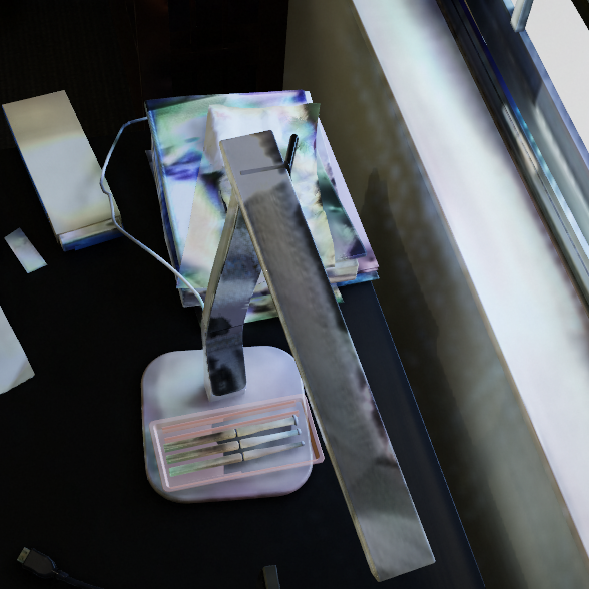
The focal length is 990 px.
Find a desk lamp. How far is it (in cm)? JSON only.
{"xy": [256, 214], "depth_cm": 74.3}
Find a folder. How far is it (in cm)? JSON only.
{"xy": [184, 151], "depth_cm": 122.3}
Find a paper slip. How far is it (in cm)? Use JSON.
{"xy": [24, 250], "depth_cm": 118.7}
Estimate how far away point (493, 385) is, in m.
1.206
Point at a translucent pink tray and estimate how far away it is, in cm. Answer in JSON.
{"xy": [167, 430], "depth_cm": 106.8}
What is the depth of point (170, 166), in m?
1.209
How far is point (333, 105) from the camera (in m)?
1.672
